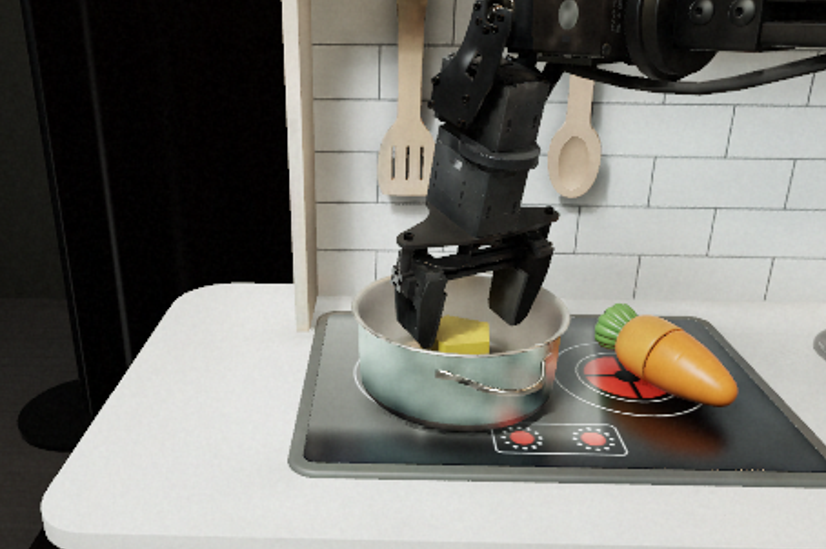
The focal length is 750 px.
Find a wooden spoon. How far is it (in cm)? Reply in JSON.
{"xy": [575, 153], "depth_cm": 51.8}
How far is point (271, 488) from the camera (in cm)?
35.9
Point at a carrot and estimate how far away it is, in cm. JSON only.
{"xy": [692, 360], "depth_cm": 41.0}
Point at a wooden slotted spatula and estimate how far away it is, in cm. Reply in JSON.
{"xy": [410, 89], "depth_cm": 49.9}
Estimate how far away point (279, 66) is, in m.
1.23
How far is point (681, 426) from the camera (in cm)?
40.3
